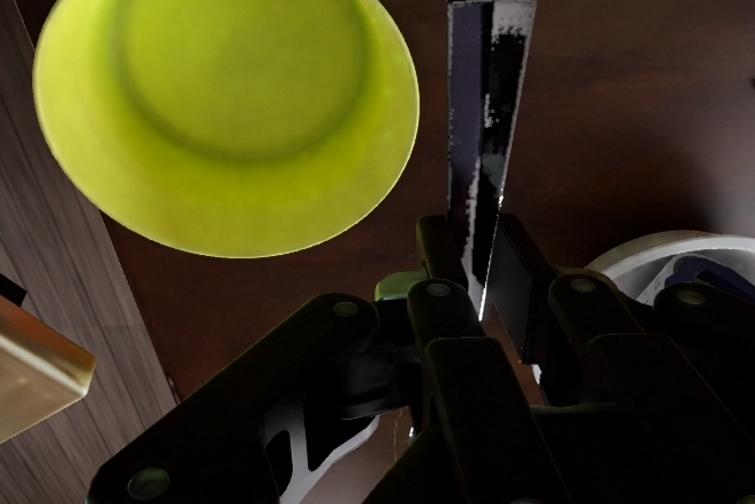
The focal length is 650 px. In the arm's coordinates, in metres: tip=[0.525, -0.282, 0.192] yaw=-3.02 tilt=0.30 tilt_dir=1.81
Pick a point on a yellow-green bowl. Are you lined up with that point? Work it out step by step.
Yellow-green bowl: at (203, 84)
Where the gripper would land: (409, 61)
Gap right in the picture ≈ -0.080 m
Gap up in the picture ≈ -0.005 m
Picture right, in the arm's axes = (cos(yaw), sin(yaw)) = (cos(-3.02), sin(-3.02)) = (-0.993, -0.121)
Picture up, in the arm's axes = (-sin(yaw), cos(yaw)) = (0.121, -0.993)
Move = gap right × picture right + gap up × picture up = -0.080 × (-0.993, -0.121) + (-0.005) × (0.121, -0.993) = (0.079, 0.015) m
Goal = tip + move = (0.525, -0.282) + (0.079, 0.015) = (0.604, -0.267) m
Distance to move = √(0.079² + 0.015²) = 0.080 m
Lined up (within 0.02 m)? 0.080 ≥ 0.02, so no
